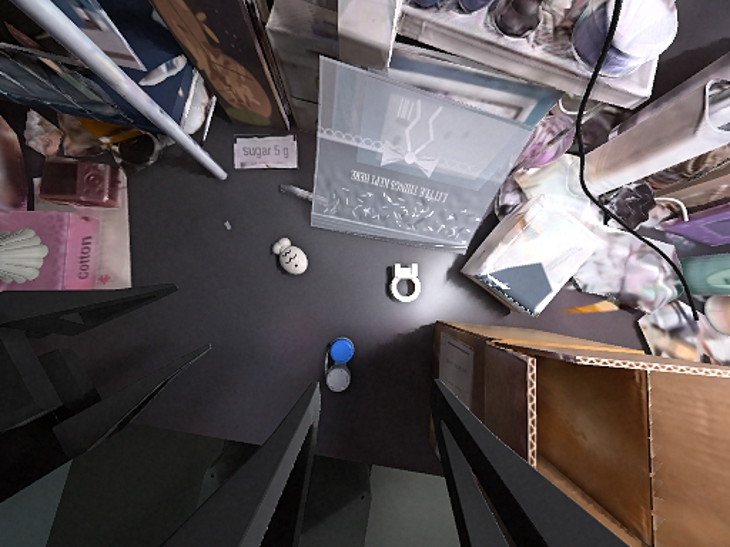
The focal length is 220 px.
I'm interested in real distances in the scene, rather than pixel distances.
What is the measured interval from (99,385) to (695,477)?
578 mm

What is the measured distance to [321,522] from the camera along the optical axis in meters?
0.555

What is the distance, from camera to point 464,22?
167 millimetres

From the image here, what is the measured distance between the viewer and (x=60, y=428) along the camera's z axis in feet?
0.380

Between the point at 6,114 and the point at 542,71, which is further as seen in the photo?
the point at 6,114

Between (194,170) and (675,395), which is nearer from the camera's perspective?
(675,395)

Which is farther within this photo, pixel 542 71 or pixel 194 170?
pixel 194 170

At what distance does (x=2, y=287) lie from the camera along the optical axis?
0.244 metres

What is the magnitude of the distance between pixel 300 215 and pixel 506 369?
279 millimetres

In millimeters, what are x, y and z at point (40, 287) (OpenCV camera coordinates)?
(-360, 15, 245)

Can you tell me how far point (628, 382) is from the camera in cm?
19.7

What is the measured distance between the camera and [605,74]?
0.539ft

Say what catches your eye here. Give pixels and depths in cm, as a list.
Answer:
- dark brown rectangular panel [216, 30]: 19.6 cm
- whitish shelf [427, 23]: 16.5 cm
- off-white ring [407, 274]: 28.7 cm

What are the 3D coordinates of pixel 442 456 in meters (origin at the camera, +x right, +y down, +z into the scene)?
(0.030, 0.071, 0.086)

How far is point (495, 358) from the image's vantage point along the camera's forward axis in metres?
0.161

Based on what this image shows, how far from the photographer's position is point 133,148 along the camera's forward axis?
0.940 feet

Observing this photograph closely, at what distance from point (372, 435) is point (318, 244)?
0.258 metres

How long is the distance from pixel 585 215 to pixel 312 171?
0.388 m
